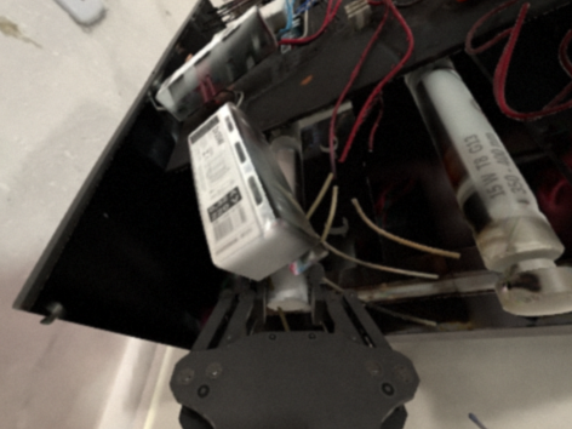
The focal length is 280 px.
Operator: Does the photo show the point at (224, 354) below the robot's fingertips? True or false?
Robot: True.
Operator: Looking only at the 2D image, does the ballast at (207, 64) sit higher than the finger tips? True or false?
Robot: True.
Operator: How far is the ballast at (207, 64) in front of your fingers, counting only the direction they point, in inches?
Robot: 4.3 in.
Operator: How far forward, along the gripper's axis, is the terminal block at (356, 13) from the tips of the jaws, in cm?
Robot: 10.8 cm.
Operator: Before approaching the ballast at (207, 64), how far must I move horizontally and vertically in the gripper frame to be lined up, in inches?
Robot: Left: 2.4 in, up: 4.5 in.
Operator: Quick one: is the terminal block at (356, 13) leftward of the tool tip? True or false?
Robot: False.
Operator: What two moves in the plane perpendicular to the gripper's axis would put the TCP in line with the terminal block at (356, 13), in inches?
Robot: Right: 2.2 in, up: 5.9 in.
